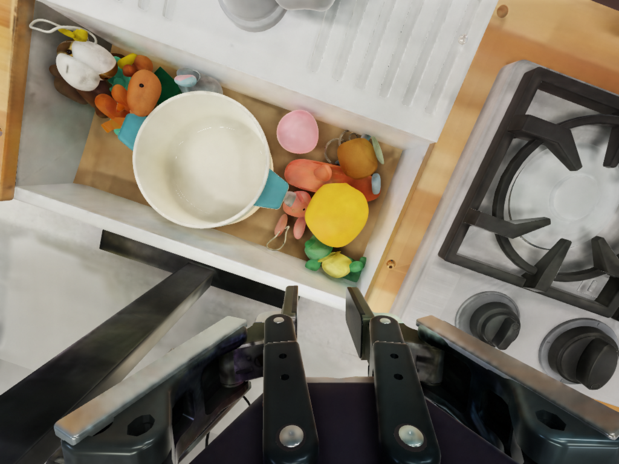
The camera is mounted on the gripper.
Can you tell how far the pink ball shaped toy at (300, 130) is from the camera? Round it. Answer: about 26 cm
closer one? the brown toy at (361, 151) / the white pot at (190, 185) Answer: the brown toy
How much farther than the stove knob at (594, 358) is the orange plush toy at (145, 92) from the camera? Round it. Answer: about 4 cm
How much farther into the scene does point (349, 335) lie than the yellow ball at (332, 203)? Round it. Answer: about 63 cm
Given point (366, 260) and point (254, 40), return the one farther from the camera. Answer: point (366, 260)
